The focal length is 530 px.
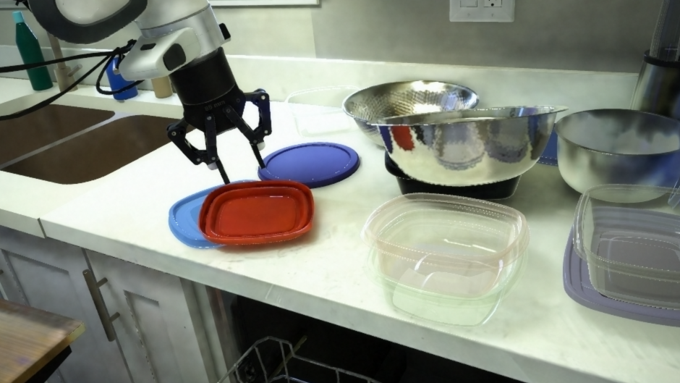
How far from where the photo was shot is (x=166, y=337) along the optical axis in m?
0.94

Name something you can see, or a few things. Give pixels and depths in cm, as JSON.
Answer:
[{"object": "large silver mixing bowl", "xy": [493, 159], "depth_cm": 68.8}, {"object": "clear container", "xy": [639, 263], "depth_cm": 60.1}, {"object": "red lid", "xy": [272, 209], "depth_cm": 82.5}]

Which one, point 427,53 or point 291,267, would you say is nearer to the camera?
point 291,267

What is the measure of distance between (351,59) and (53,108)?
1037mm

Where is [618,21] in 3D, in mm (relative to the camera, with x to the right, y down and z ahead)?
(492, -300, 936)

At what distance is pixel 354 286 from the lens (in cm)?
66.3

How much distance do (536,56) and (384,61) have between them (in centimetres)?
32.3

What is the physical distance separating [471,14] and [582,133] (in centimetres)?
33.5

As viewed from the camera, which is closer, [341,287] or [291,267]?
[341,287]

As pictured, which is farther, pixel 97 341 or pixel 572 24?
pixel 97 341

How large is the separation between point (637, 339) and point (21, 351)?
33.65 inches

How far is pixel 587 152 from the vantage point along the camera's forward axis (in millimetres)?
743

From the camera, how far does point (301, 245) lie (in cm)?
75.7

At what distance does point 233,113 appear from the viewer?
0.69 metres

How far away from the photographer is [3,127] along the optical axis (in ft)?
5.28

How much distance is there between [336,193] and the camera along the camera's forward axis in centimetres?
88.6

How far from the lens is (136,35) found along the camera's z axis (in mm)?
1525

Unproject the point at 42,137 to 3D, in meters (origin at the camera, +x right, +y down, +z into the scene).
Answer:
(-0.950, -0.173, 1.714)
